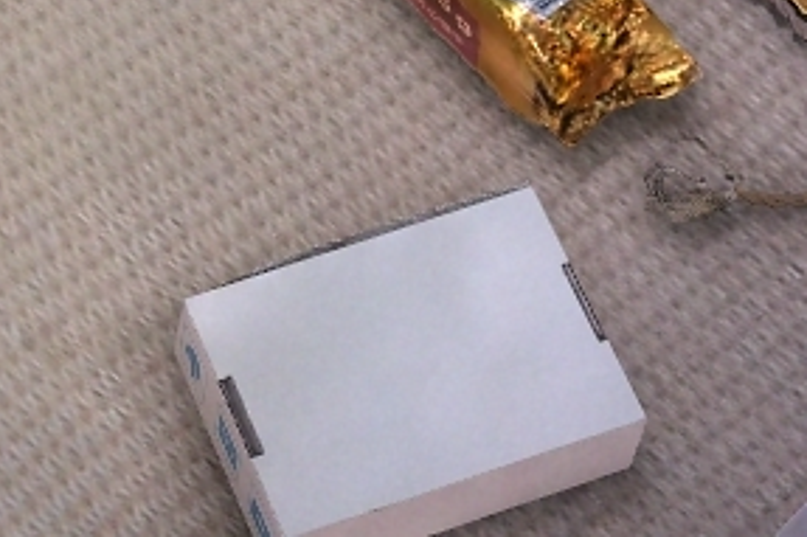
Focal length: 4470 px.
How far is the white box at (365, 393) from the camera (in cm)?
149.7
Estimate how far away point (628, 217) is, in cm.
155.8
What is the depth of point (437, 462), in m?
1.467
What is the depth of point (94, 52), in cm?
159.1
